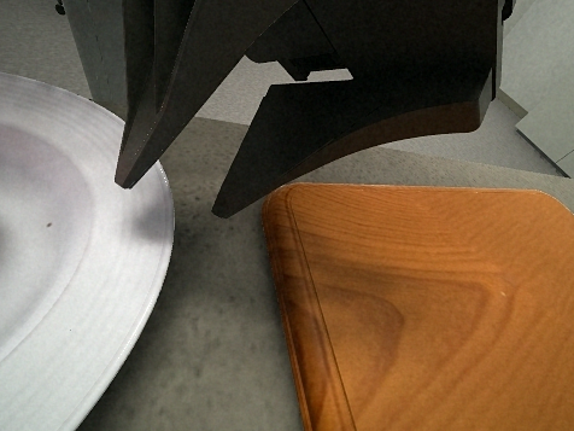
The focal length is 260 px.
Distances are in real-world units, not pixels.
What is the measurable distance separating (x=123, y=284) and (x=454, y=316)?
0.574 feet

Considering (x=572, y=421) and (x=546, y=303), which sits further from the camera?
(x=546, y=303)

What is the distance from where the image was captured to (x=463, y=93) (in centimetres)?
8.3

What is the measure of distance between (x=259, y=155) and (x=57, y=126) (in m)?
0.116

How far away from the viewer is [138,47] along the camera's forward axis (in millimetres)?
94

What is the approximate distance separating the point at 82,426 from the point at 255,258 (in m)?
0.102

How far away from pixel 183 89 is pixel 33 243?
0.124 metres

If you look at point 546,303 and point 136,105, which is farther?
point 546,303

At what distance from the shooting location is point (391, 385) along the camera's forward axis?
123 millimetres

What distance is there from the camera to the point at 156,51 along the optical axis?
0.265ft

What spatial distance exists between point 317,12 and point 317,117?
37mm

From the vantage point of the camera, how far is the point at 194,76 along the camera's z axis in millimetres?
70

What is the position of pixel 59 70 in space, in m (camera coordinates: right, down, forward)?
(-1.268, -0.806, 1.439)

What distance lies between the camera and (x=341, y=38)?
93mm

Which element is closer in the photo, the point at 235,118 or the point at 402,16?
the point at 402,16

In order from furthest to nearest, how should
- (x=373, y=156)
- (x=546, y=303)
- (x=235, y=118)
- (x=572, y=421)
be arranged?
(x=235, y=118) → (x=373, y=156) → (x=546, y=303) → (x=572, y=421)

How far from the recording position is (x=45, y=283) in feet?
0.387

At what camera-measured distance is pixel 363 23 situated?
3.28 inches

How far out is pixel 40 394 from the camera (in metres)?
0.078

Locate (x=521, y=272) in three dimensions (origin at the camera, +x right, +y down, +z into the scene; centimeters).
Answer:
(17.6, 4.3, 19.7)

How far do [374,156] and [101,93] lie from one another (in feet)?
1.807

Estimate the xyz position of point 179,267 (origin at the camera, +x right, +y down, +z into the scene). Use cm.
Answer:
(-6.1, 2.9, 14.7)

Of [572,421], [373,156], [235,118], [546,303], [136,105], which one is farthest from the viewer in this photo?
[235,118]
